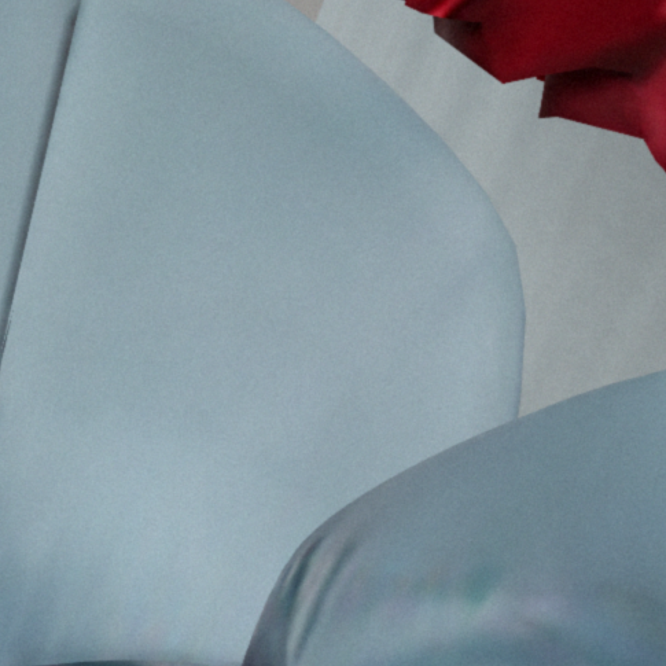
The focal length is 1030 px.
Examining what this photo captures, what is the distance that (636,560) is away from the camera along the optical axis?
0.465 ft

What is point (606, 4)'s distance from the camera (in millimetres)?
458

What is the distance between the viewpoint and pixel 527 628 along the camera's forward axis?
5.49 inches

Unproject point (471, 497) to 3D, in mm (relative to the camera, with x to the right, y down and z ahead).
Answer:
(23, 27, 168)

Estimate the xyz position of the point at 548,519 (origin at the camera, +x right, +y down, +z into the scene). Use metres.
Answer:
(0.033, 0.028, 0.153)

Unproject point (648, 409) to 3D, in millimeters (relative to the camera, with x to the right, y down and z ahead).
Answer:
(52, 12, 165)

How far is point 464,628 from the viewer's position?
146mm

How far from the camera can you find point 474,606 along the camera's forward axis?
0.148 meters

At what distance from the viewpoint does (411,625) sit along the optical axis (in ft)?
0.506

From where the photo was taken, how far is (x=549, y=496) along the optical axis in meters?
0.156

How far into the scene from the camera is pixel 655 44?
442mm

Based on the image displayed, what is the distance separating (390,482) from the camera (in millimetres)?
203
